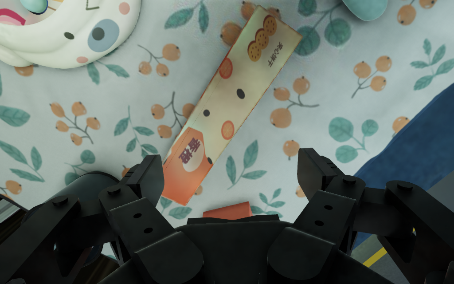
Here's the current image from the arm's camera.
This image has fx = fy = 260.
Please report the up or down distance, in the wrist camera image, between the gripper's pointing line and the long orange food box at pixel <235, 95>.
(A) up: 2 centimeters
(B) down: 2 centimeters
A
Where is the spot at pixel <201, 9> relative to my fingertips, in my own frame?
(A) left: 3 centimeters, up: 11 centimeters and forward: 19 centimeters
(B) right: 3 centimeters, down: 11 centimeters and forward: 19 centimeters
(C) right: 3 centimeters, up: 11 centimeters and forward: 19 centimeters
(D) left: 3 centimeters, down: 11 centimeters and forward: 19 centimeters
A
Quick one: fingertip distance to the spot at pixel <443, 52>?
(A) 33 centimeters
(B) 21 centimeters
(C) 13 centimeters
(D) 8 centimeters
A
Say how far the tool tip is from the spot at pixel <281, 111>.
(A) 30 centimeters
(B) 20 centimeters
B
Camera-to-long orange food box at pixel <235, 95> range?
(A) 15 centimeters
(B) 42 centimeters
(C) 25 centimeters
C
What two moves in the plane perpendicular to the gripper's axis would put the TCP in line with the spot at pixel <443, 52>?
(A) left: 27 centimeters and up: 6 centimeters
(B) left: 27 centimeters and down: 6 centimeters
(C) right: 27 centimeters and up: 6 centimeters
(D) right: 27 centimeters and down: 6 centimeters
C
